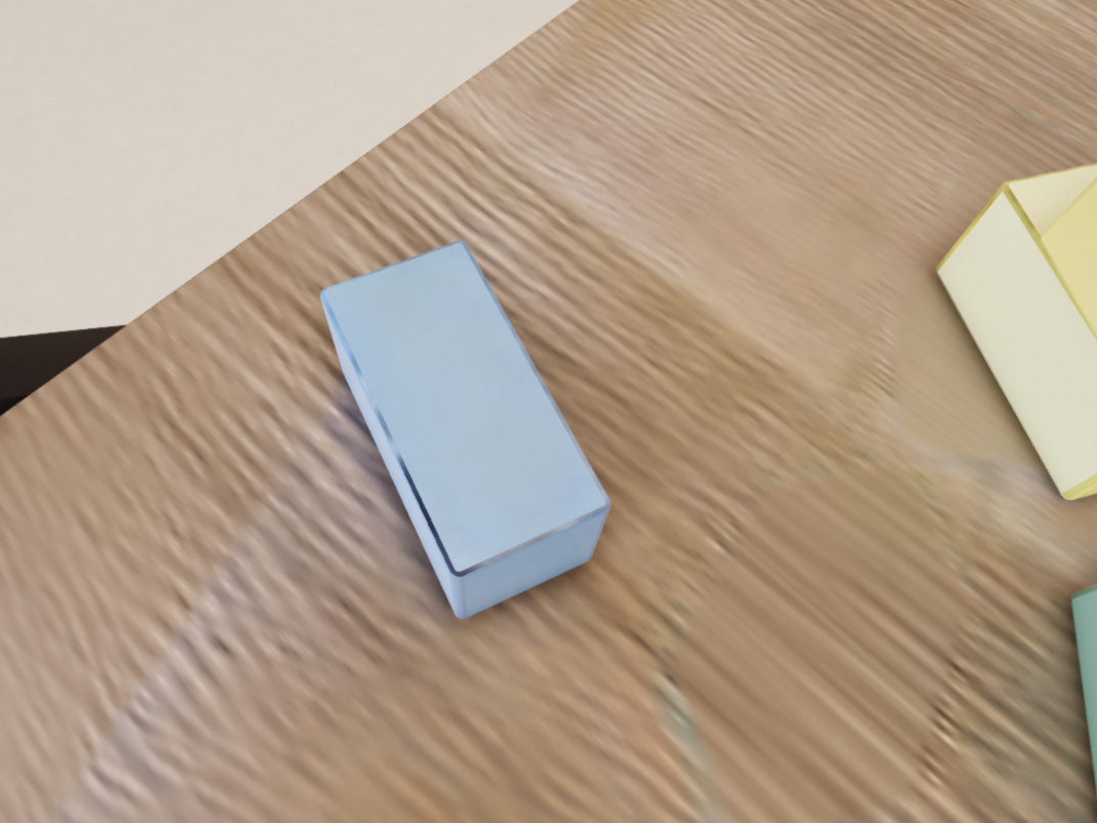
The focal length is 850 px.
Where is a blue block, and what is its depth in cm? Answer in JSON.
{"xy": [494, 512], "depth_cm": 13.8}
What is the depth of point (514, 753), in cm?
15.1
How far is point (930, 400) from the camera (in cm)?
18.4
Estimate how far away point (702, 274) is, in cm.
19.4
